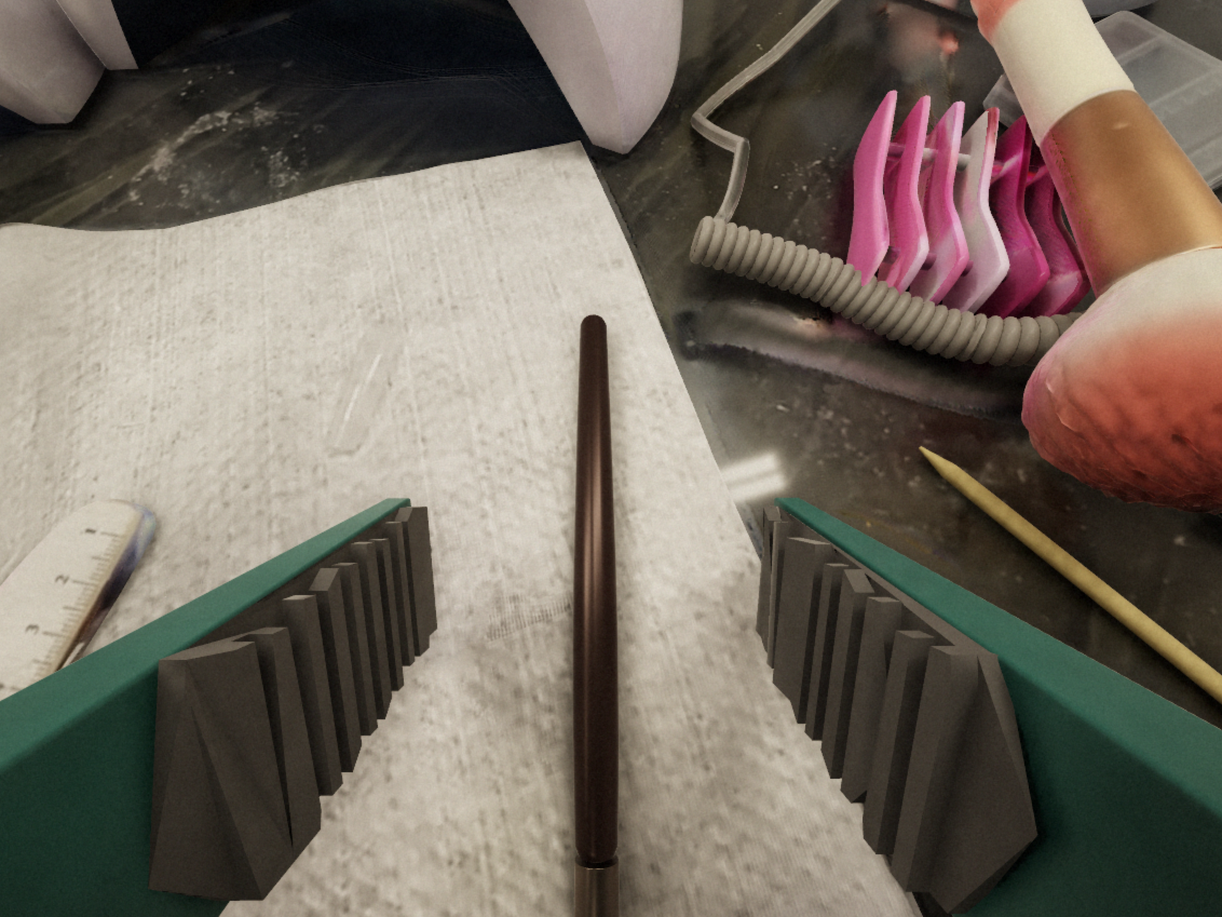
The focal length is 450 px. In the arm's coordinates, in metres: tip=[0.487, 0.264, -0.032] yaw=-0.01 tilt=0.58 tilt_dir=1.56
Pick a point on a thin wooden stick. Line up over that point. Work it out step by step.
Thin wooden stick: pixel (1075, 570)
Going straight down, the gripper lands at: (592, 573)
Error right in the picture ≈ 0.097 m
Error up in the picture ≈ 0.001 m
Picture right, in the arm's axes = (cos(yaw), sin(yaw)) = (cos(-0.01), sin(-0.01)) = (1.000, -0.010)
Picture up, in the arm's axes = (-sin(yaw), cos(yaw)) = (0.010, 1.000)
Move = error right × picture right + error up × picture up = 0.097 × (1.000, -0.010) + 0.001 × (0.010, 1.000) = (0.097, 0.000) m
Goal = tip + move = (0.487, 0.264) + (0.097, 0.000) = (0.584, 0.264) m
Distance to move = √(0.097² + 0.000²) = 0.097 m
Lined up before moving (within 0.02 m)? 0.097 ≥ 0.02, so no
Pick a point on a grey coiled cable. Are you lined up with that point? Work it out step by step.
Grey coiled cable: pixel (773, 254)
Going straight down, the gripper lands at: (592, 573)
Error right in the picture ≈ 0.043 m
Error up in the picture ≈ 0.074 m
Picture right, in the arm's axes = (cos(yaw), sin(yaw)) = (cos(-0.01), sin(-0.01)) = (1.000, -0.010)
Picture up, in the arm's axes = (-sin(yaw), cos(yaw)) = (0.010, 1.000)
Move = error right × picture right + error up × picture up = 0.043 × (1.000, -0.010) + 0.074 × (0.010, 1.000) = (0.044, 0.074) m
Goal = tip + move = (0.487, 0.264) + (0.044, 0.074) = (0.531, 0.338) m
Distance to move = √(0.044² + 0.074²) = 0.086 m
Lined up (within 0.02 m)? 0.086 ≥ 0.02, so no
